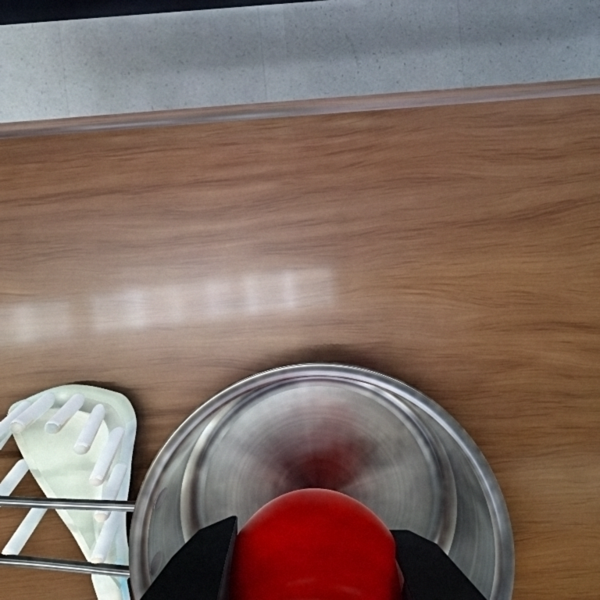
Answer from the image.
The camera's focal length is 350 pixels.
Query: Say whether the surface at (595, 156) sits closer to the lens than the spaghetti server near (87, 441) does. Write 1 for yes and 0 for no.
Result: 0
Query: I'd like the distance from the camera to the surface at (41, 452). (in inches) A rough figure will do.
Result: It's 4 inches away.
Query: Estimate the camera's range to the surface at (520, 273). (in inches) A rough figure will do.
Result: It's about 4 inches away.
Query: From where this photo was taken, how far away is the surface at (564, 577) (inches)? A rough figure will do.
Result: 5 inches, roughly.
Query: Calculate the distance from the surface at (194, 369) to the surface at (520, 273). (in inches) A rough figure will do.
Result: Around 4 inches.
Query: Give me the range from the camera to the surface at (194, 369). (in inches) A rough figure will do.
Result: Maybe 5 inches.
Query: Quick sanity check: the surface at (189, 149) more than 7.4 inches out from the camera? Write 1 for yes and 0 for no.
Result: 0
